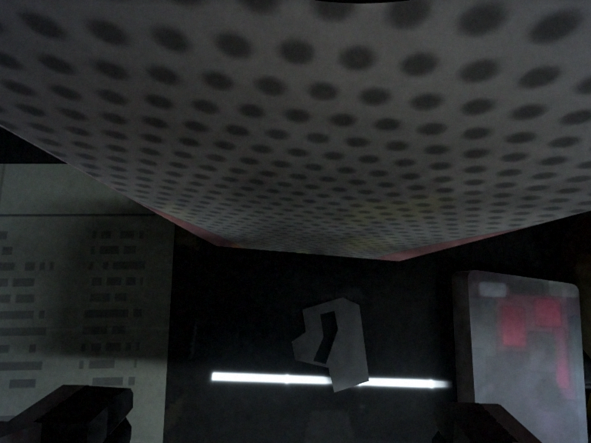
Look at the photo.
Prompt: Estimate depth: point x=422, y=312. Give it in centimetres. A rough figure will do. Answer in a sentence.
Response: It's 13 centimetres away.

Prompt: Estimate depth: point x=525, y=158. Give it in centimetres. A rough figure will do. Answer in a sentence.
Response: It's 3 centimetres away.

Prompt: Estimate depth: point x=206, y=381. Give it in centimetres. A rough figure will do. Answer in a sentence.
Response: It's 13 centimetres away.

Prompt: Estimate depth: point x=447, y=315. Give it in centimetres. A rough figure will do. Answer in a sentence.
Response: It's 13 centimetres away.

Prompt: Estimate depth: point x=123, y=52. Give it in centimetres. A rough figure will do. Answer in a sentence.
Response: It's 2 centimetres away.

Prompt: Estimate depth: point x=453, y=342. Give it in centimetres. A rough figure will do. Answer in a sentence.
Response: It's 13 centimetres away.

